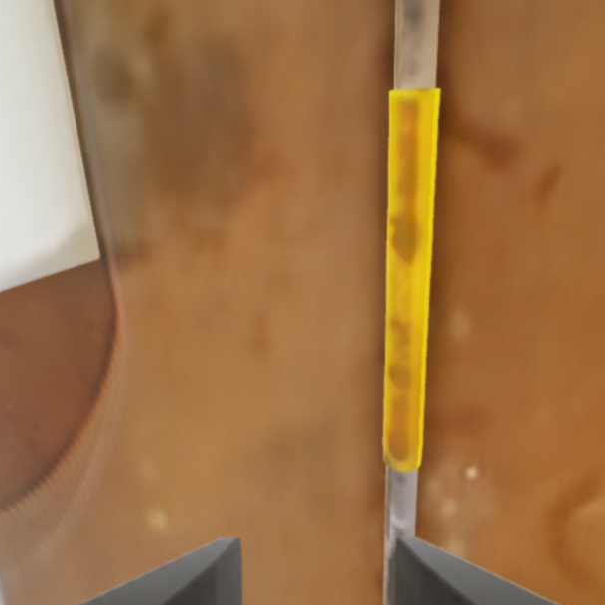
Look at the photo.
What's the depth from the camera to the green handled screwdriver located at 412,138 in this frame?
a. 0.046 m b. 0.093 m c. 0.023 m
b. 0.093 m
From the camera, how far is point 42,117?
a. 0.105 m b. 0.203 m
a. 0.105 m
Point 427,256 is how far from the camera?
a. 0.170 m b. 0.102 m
b. 0.102 m
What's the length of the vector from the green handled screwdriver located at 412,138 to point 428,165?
0.006 m.
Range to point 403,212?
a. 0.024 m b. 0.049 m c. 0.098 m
c. 0.098 m
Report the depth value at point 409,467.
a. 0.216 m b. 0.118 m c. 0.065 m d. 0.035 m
b. 0.118 m
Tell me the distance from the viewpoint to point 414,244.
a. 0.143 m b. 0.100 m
b. 0.100 m
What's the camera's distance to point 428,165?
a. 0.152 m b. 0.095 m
b. 0.095 m
